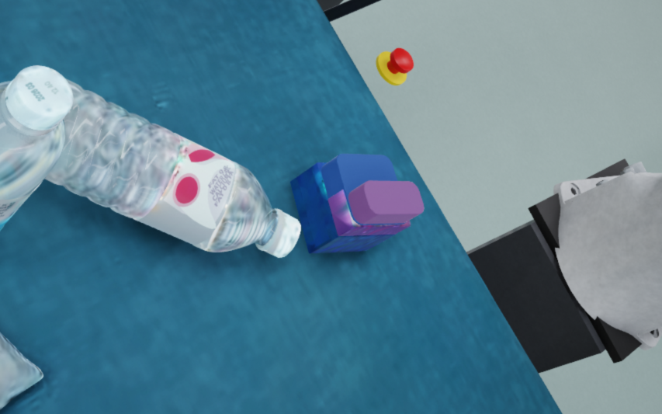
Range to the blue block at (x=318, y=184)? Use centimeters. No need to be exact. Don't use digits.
Seventy-two centimetres.
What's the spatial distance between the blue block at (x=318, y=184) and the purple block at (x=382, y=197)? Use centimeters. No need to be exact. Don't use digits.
Six centimetres.
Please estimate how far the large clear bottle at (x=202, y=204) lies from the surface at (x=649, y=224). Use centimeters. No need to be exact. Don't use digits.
Forty-six centimetres.
